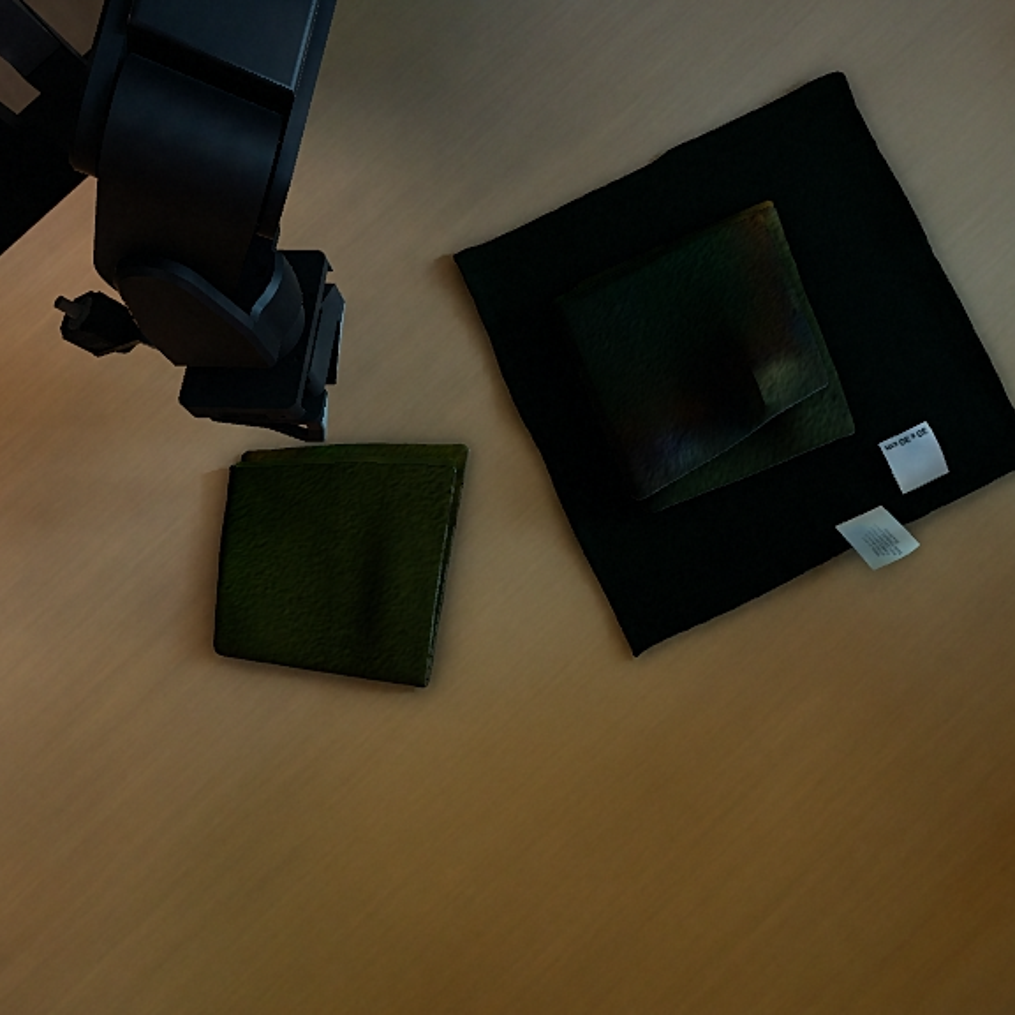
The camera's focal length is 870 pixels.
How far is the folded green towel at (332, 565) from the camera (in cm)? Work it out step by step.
True size ≈ 15.8 cm
Edge pixels: (316, 671), (351, 444)
Apparent size = sqrt((351 - 316)^2 + (671 - 444)^2) = 230 px
Distance = focal length * true size / apparent size = 870 * 15.8 / 230 = 59.8 cm
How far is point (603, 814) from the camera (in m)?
0.578
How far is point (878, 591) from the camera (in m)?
0.584
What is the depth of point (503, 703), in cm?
59.1
